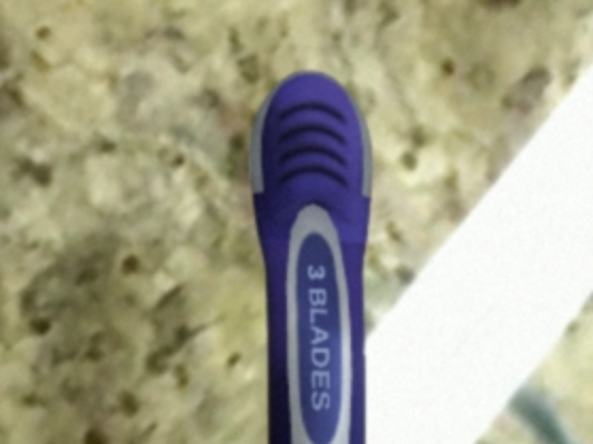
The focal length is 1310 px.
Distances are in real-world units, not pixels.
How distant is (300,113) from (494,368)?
0.092 meters

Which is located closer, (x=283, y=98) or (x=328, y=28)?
(x=283, y=98)

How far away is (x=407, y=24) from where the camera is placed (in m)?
0.264

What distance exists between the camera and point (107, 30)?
0.255 m

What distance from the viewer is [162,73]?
255mm

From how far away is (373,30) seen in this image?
263 mm

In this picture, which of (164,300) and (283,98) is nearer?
(283,98)

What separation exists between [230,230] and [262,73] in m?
0.032

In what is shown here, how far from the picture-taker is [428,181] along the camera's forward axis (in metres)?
0.261

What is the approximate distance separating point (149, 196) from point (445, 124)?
61 mm

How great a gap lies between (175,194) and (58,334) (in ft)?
0.115

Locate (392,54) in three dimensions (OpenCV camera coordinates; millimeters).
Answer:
(19, -33, 263)

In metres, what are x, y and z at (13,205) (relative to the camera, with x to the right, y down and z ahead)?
(-0.054, -0.003, 0.248)

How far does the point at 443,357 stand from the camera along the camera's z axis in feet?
0.842

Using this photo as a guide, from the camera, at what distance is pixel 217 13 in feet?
0.848

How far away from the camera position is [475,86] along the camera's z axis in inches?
10.42
